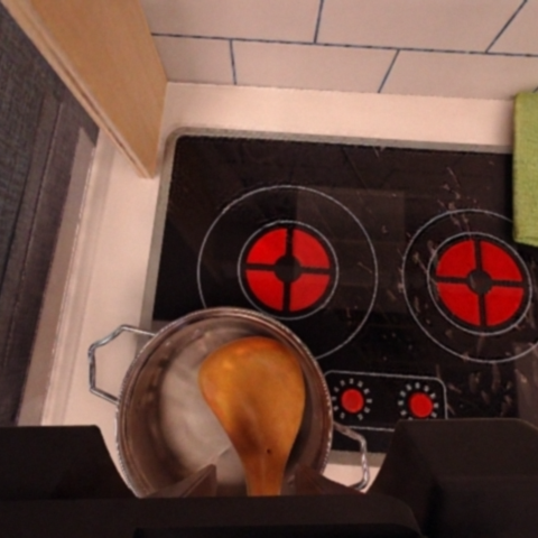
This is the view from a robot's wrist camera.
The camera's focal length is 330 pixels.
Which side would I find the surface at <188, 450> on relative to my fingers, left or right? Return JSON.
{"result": "left"}
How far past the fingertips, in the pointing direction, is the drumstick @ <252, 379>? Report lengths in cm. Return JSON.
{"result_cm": 2.1}
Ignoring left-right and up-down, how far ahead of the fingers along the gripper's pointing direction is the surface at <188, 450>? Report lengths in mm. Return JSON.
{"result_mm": 31}
